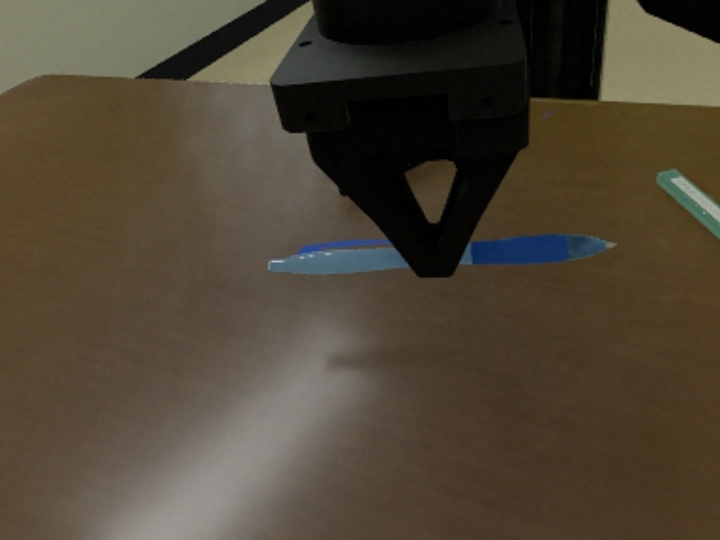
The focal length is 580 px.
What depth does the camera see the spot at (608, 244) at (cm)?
22.2 cm
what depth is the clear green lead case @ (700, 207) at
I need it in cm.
28.2 cm
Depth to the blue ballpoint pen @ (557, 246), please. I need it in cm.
22.3 cm
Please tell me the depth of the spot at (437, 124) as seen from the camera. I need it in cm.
17.2 cm
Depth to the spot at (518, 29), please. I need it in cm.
15.3 cm
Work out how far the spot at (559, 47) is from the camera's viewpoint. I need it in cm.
63.6 cm
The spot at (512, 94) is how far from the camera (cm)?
14.0 cm
